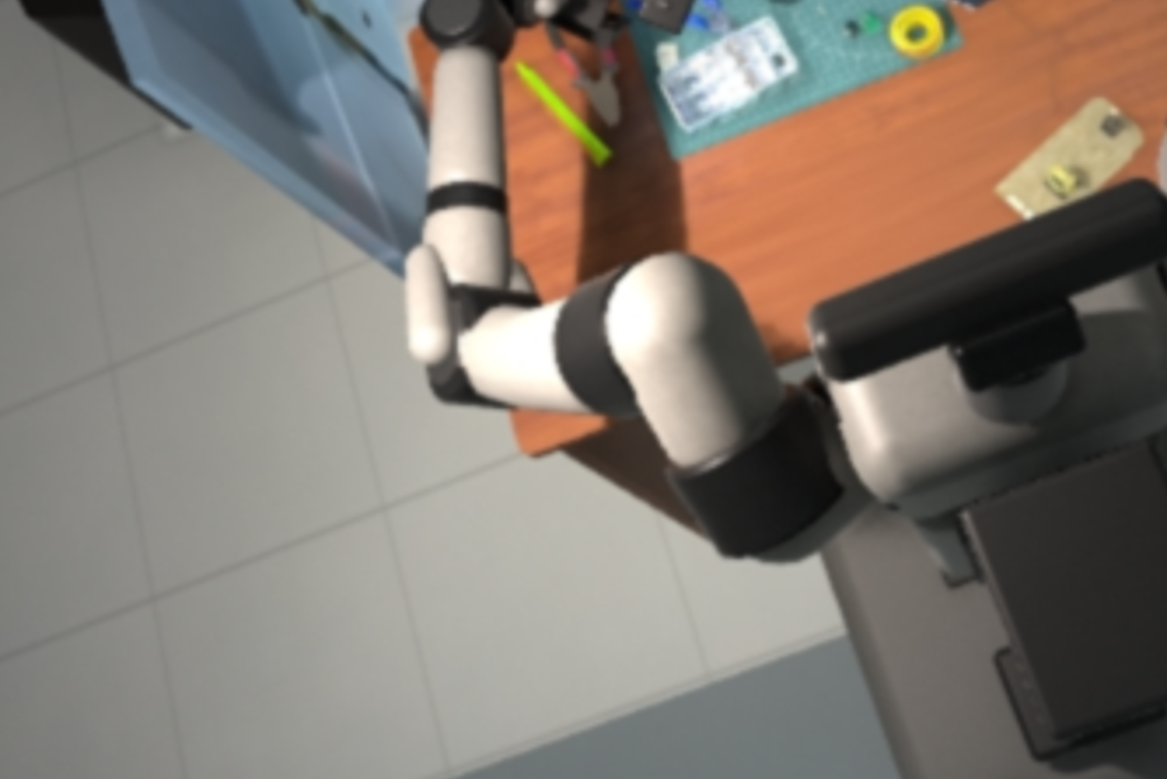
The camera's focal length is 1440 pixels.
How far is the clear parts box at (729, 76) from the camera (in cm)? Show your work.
True span ≈ 13.1 cm
Endpoints: (671, 108), (788, 45)
Span in the image = sqrt((788 - 671)^2 + (108 - 45)^2) = 133 px
Distance from the camera = focal length * true span / span in the image = 1440 * 13.1 / 133 = 141.8 cm
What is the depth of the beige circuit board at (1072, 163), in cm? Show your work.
True span ≈ 13.3 cm
Endpoints: (1019, 213), (1124, 117)
Span in the image = sqrt((1124 - 1019)^2 + (213 - 117)^2) = 142 px
Distance from the camera = focal length * true span / span in the image = 1440 * 13.3 / 142 = 134.9 cm
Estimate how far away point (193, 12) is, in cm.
154.0
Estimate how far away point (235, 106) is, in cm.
150.4
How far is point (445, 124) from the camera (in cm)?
111.3
